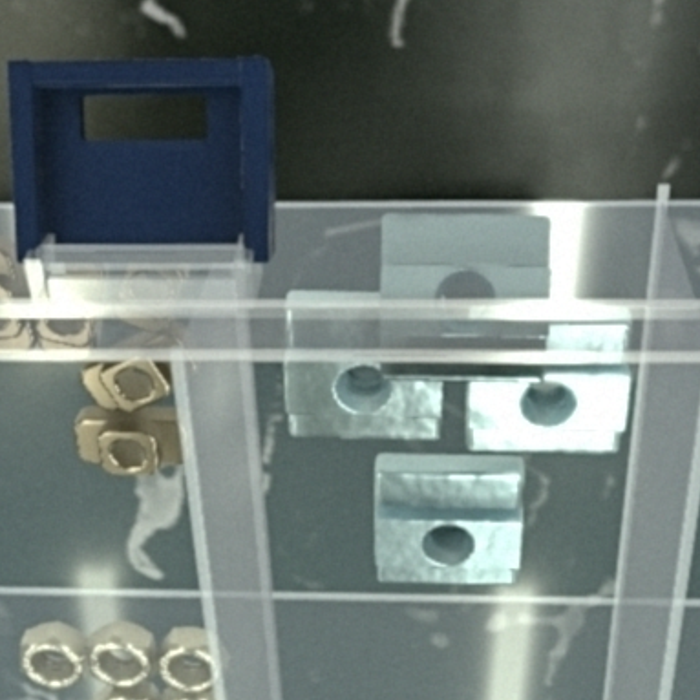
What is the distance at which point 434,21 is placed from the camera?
152mm

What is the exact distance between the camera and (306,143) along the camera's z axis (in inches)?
6.32

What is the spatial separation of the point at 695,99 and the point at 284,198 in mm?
49

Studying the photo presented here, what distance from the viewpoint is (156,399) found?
171 mm

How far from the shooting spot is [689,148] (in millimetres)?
158

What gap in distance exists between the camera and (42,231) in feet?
0.450

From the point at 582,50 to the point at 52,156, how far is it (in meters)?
0.060

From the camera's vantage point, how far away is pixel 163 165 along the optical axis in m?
0.137

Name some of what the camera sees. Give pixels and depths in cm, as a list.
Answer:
- silver square nut (439, 499): 17.9 cm

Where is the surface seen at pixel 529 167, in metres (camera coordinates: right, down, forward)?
(0.021, -0.021, 0.160)

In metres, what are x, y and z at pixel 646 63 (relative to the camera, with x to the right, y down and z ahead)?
(0.033, -0.032, 0.153)

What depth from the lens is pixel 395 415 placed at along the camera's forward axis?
0.168 metres

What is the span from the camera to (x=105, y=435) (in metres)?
0.175
